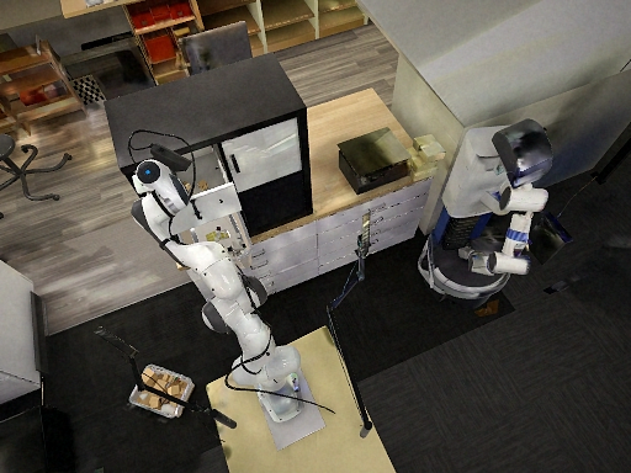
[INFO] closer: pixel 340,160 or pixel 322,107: Pixel 340,160.
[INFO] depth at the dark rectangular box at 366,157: 2.28 m.
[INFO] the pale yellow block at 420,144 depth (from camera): 2.34 m.
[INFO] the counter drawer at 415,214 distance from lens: 2.76 m.
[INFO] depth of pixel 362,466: 1.64 m.
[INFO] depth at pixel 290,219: 2.26 m.
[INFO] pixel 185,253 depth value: 1.23 m.
